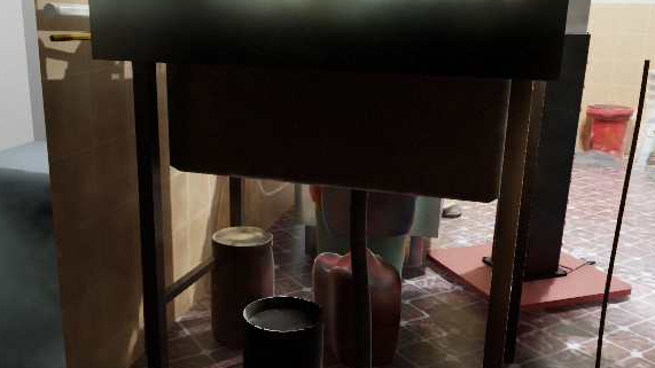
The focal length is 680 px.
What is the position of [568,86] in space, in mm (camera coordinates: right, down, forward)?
(694, -281, 1997)

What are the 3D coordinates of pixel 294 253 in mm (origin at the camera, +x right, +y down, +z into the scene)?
(-117, 245, 2367)

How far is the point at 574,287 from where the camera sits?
207.9cm

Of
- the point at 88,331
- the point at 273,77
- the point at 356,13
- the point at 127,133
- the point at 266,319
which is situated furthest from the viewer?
the point at 266,319

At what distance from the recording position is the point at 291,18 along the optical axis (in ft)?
3.597

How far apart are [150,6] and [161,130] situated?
535 millimetres

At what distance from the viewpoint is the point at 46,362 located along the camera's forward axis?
5.250ft

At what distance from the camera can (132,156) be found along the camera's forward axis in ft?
5.019

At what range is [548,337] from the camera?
6.002 feet

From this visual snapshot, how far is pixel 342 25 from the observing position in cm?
107.5

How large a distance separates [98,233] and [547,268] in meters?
1.393

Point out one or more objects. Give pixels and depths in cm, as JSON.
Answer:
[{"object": "dark pot", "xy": [277, 330], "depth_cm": 155.2}, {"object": "metal sink", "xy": [275, 112], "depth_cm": 128.2}]

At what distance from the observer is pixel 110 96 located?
55.84 inches

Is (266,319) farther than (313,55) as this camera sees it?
Yes

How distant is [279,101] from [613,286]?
135.0 cm

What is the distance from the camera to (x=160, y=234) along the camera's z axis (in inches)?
54.46

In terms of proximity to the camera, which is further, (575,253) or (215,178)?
(575,253)

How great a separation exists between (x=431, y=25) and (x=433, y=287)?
1241mm
